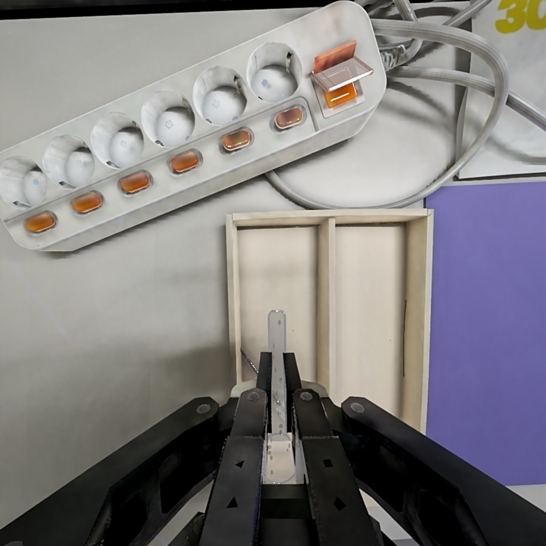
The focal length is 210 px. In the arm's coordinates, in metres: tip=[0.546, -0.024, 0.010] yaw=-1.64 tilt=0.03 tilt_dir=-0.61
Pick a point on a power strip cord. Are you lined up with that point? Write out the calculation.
Power strip cord: pixel (499, 90)
Where the gripper would land: (274, 324)
Offset right in the picture ≈ 0.170 m
Offset up in the picture ≈ 0.194 m
Picture right, in the arm's axes = (cos(yaw), sin(yaw)) = (cos(-1.64), sin(-1.64)) = (-0.069, -0.998)
Picture up, in the arm's axes = (-sin(yaw), cos(yaw)) = (0.998, -0.069)
Move = offset right * picture right + offset up * picture up = 0.170 * (-0.069, -0.998) + 0.194 * (0.998, -0.069) = (0.182, -0.183) m
Target = tip + move = (0.546, -0.024) + (0.182, -0.183) = (0.728, -0.207) m
Length of the move = sqrt(0.182^2 + (-0.183)^2) = 0.258 m
Lined up (within 0.02 m)? 0.258 >= 0.02, so no
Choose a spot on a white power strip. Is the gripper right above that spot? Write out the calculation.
White power strip: pixel (269, 86)
Where the gripper would land: (274, 324)
Offset right in the picture ≈ -0.005 m
Offset up in the picture ≈ 0.203 m
Picture right, in the arm's axes = (cos(yaw), sin(yaw)) = (cos(-1.64), sin(-1.64)) = (-0.069, -0.998)
Picture up, in the arm's axes = (-sin(yaw), cos(yaw)) = (0.998, -0.069)
Move = offset right * picture right + offset up * picture up = -0.005 * (-0.069, -0.998) + 0.203 * (0.998, -0.069) = (0.203, -0.009) m
Target = tip + move = (0.546, -0.024) + (0.203, -0.009) = (0.749, -0.033) m
Length of the move = sqrt(0.203^2 + (-0.009)^2) = 0.203 m
Lined up (within 0.02 m)? 0.203 >= 0.02, so no
